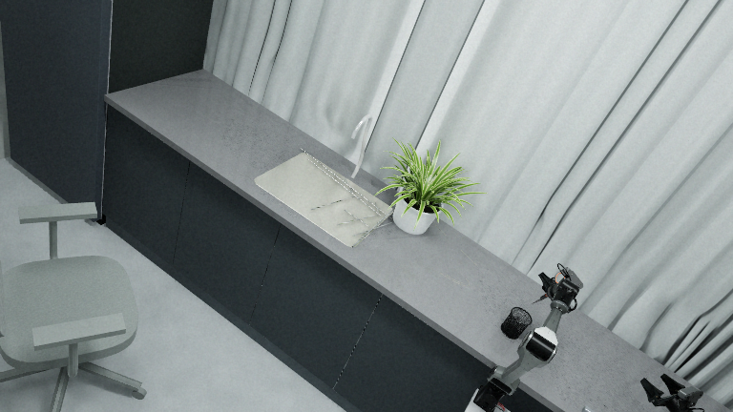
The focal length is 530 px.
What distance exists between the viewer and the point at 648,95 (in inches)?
77.77

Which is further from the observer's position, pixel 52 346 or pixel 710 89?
pixel 710 89

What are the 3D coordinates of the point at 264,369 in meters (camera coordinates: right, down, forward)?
(-0.502, 0.808, 2.625)

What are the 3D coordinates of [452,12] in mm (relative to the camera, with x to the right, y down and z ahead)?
(359, -804, 2213)

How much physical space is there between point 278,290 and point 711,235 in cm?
180.3

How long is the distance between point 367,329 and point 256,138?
107.2 centimetres

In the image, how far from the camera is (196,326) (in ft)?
8.804

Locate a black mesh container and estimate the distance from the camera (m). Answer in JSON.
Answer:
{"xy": [508, 332], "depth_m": 2.103}

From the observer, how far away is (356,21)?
2443mm

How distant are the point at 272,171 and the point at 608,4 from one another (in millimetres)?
1519

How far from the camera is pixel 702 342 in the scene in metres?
2.222

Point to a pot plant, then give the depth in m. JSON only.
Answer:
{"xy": [412, 211], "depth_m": 2.336}

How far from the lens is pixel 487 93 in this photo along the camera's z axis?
227.4 centimetres

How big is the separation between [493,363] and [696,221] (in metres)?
0.954

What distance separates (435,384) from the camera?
2.206 meters

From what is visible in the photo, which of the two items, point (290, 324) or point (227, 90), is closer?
point (290, 324)

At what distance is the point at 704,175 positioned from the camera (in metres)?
1.995

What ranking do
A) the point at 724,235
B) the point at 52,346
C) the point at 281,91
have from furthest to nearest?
the point at 281,91 > the point at 724,235 > the point at 52,346

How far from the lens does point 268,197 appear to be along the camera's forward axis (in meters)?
2.289
